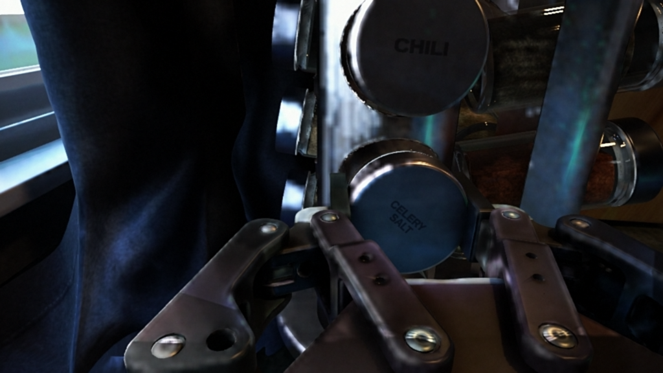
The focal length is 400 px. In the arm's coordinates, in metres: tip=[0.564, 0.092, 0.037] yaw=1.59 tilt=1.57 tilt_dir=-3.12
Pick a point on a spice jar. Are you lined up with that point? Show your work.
Spice jar: pixel (633, 157)
Going straight down, the gripper lands at: (391, 230)
Offset right in the picture: about 0.111 m
Offset up in the picture: about 0.012 m
Picture right, in the arm's axes = (cos(yaw), sin(yaw)) = (cos(1.59), sin(1.59)) = (-0.019, 1.000)
Picture up, in the arm's axes = (-sin(yaw), cos(yaw)) = (-1.000, -0.019)
Move = offset right * picture right + offset up * picture up = 0.111 * (-0.019, 1.000) + 0.012 * (-1.000, -0.019) = (-0.014, 0.111) m
New position = tip + move = (0.564, 0.092) + (-0.014, 0.111) = (0.550, 0.203) m
Length of the move = sqrt((-0.014)^2 + 0.111^2) = 0.112 m
Lined up (within 0.02 m)? 0.112 >= 0.02, so no
